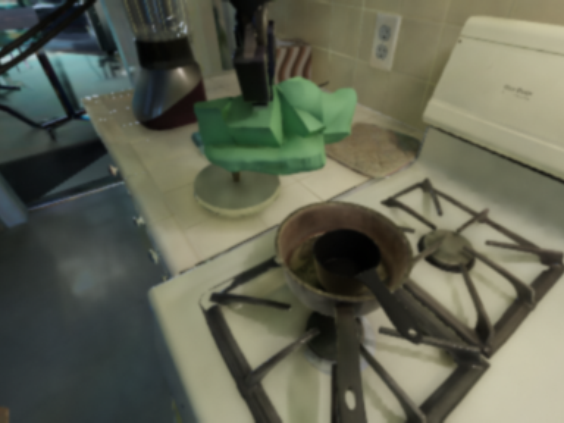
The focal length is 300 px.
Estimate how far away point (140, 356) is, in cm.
121.4
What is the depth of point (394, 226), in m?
0.38
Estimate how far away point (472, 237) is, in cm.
49.2
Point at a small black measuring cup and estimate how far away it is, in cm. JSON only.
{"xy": [354, 259], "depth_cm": 38.6}
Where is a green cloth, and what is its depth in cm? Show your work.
Location: (276, 147)
Edge pixels: (204, 148), (353, 112)
Span in the image = √((353 − 204)² + (148 − 112)²) = 153 px
Real span ≈ 17.8 cm
Distance = focal length × real span ÷ span in the image = 300 × 17.8 ÷ 153 = 34.9 cm
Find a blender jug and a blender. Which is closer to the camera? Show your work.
Blender jug: pixel (154, 18), depth ≈ 60.2 cm
Blender: pixel (162, 100), depth ≈ 68.0 cm
Comparison: 60.2 < 68.0
Answer: blender jug
